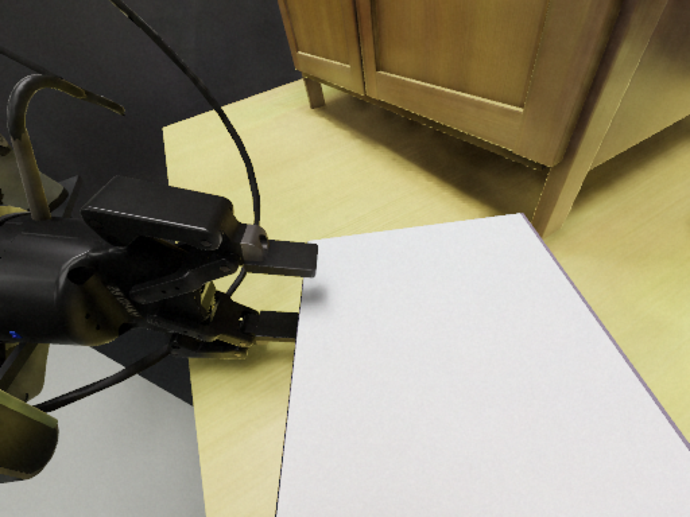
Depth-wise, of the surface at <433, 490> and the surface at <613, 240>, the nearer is the surface at <433, 490>.
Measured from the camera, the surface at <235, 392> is nine inches away.
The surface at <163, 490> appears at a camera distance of thirty-three inches.
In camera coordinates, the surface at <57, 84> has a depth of six inches.
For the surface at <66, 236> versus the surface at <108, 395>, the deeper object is the surface at <108, 395>.
